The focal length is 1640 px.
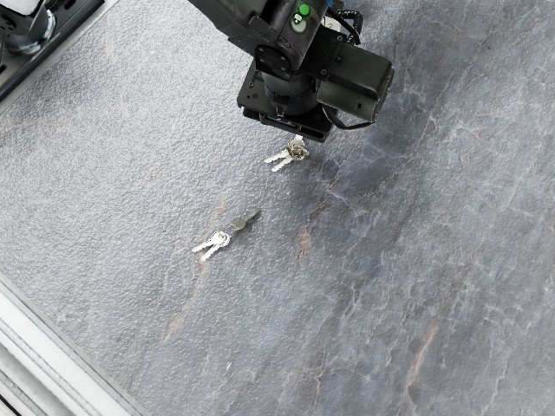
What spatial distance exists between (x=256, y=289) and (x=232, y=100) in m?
0.224

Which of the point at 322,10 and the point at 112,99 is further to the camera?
the point at 112,99

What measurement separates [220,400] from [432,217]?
0.301m

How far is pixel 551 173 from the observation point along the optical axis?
1.770m

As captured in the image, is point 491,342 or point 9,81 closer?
point 491,342

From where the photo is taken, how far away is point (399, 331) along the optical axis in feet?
5.661

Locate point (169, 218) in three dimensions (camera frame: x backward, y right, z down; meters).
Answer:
(-1.789, -0.118, 0.012)

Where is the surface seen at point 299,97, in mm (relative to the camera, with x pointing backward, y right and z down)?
(-1619, 22, -109)

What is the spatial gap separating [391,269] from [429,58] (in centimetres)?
25.1

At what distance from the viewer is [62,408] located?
177.4 centimetres

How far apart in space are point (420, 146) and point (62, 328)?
0.437m

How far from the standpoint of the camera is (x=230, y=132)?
1.817 meters

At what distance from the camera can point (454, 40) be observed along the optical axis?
1832mm

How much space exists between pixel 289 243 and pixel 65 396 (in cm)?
29.1

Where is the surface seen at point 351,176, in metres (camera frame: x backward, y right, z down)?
(-1.788, 0.081, -0.035)

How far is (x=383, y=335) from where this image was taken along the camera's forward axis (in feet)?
5.661

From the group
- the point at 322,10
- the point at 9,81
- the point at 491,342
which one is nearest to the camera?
the point at 322,10

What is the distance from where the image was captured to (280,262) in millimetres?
1762

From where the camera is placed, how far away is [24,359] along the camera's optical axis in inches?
69.62

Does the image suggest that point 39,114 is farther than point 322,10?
Yes

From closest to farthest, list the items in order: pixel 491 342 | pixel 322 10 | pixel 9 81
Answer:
1. pixel 322 10
2. pixel 491 342
3. pixel 9 81

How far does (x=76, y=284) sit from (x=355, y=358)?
31.4 cm

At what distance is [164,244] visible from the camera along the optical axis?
1.780m
